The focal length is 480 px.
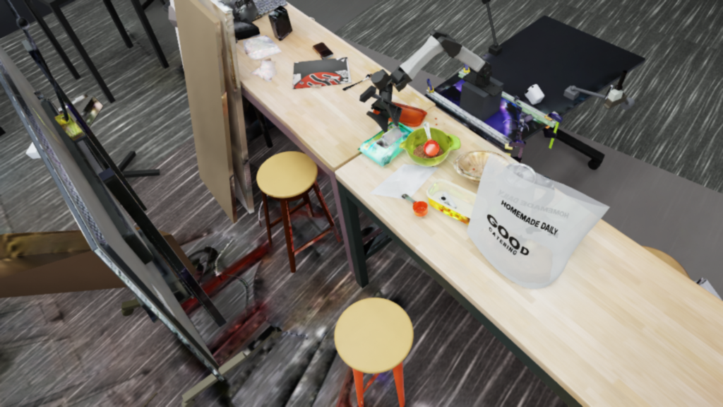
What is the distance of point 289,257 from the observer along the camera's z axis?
2767 millimetres

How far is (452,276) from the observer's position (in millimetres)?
1701

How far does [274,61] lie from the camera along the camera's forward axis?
2584mm

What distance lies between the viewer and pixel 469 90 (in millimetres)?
2323

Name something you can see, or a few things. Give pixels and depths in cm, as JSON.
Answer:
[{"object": "green bowl", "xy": [440, 138], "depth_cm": 205.4}, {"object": "stool", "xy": [299, 168], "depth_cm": 250.4}, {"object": "translucent plastic bag", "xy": [534, 209], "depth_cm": 145.7}]

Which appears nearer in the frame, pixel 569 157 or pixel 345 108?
pixel 345 108

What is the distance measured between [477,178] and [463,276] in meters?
0.40

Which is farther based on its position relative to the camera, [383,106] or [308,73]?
[308,73]

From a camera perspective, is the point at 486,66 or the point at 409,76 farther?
the point at 486,66

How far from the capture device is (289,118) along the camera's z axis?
2290mm

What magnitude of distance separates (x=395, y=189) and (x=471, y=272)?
0.47m

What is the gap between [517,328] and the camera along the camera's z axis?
1.57 metres

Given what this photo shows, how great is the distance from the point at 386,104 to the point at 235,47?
2.892ft

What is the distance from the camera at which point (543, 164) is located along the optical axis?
10.630 ft

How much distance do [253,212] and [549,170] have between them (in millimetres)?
1976

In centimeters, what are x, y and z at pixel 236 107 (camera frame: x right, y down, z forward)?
(-66.7, -51.0, 257.7)

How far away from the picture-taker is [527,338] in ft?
5.06

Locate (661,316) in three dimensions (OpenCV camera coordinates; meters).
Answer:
(0.960, 0.363, 1.550)
